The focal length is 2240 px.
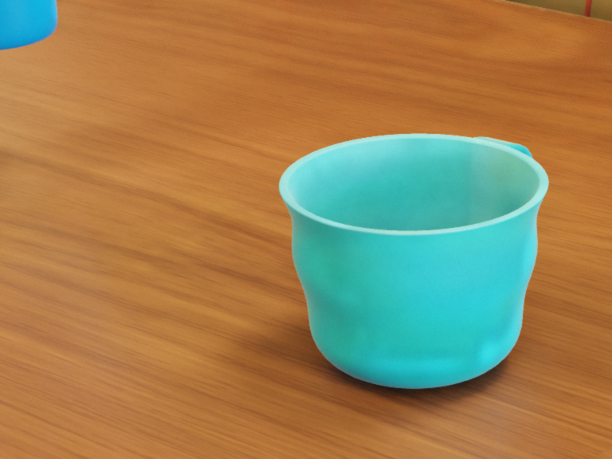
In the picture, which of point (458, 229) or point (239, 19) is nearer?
point (458, 229)

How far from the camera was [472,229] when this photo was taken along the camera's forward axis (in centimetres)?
46.0

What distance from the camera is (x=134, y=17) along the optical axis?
0.74 metres

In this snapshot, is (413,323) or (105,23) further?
(105,23)

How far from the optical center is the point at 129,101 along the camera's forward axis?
0.66 metres

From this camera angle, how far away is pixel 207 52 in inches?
27.74

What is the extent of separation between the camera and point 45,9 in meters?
0.60

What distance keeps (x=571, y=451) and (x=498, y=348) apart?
0.03m

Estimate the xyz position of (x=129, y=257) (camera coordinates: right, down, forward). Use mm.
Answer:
(-44, 7, 558)

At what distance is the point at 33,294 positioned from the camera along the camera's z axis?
0.54 metres

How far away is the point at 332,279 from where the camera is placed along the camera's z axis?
1.549 ft

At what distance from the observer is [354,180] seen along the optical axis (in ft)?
1.67

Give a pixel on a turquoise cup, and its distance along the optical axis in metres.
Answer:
[442,284], 0.466 metres

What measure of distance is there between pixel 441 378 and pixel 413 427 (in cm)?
1.4

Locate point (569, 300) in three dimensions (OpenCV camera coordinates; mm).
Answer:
(62, 17, 526)

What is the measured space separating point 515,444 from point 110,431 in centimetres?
8.5

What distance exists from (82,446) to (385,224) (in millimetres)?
93

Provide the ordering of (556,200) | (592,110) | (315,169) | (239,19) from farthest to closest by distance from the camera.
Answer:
(239,19) → (592,110) → (556,200) → (315,169)
